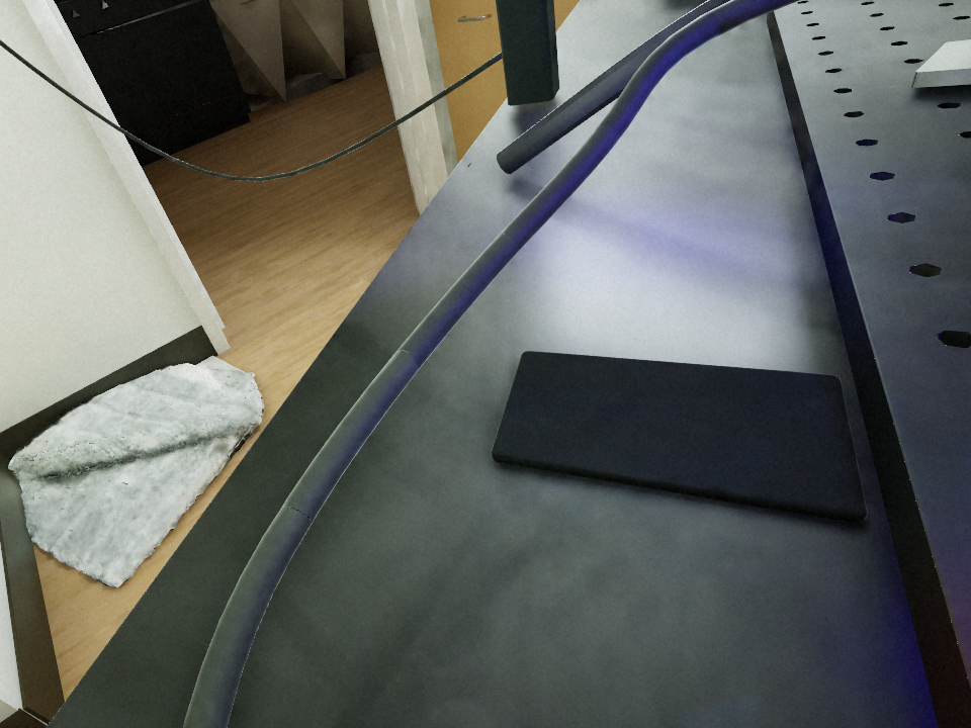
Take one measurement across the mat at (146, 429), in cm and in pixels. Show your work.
Actual size ≈ 61.7 cm
Edges: (43, 550), (208, 358)
Apparent size = √((208 - 43)² + (550 - 358)²) = 253 px
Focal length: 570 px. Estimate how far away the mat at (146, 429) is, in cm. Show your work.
Depth = focal length · actual size / apparent size = 570 · 61.7 / 253 = 139.0 cm
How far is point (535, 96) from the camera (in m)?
0.32
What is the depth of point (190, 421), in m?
1.33
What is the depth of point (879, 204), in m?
0.15
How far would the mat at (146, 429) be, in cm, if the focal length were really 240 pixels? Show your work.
Depth = focal length · actual size / apparent size = 240 · 61.7 / 253 = 58.5 cm
